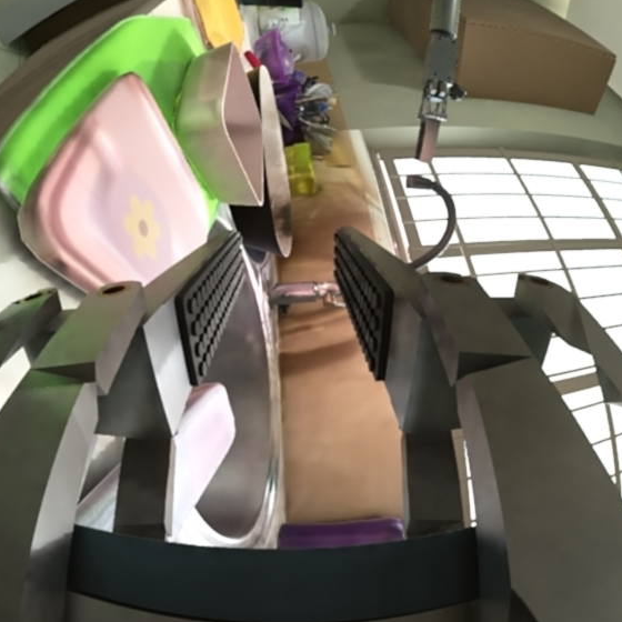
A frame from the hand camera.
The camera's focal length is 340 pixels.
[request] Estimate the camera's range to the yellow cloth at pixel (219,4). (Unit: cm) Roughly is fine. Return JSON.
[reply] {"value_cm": 39}
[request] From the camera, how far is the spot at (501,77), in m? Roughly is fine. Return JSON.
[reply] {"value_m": 0.89}
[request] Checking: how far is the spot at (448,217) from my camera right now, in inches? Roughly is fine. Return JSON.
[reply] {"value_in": 22}
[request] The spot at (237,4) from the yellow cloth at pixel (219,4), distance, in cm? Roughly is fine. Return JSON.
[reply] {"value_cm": 19}
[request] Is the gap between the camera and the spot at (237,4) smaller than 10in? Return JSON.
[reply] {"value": false}
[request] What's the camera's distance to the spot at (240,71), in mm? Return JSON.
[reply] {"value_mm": 300}
